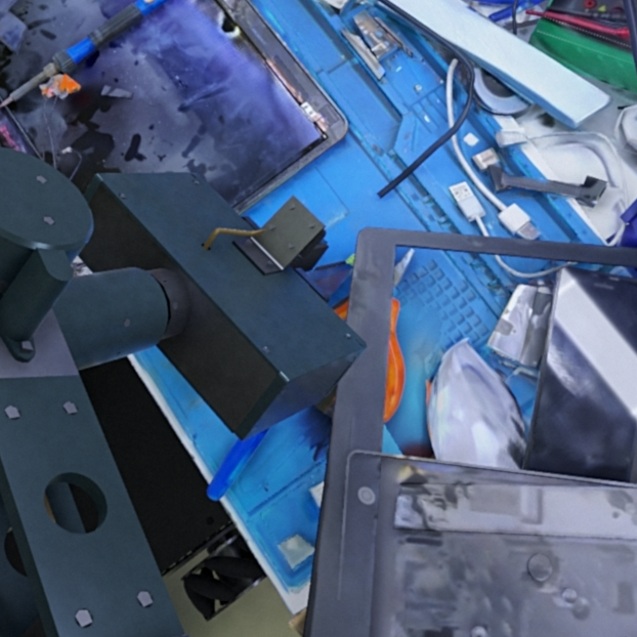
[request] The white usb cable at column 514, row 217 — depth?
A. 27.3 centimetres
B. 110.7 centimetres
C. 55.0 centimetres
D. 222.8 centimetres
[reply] C.
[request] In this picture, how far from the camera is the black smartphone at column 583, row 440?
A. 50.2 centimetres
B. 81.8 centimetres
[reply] A.
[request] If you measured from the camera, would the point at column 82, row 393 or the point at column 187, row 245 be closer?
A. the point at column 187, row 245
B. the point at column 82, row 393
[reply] B.
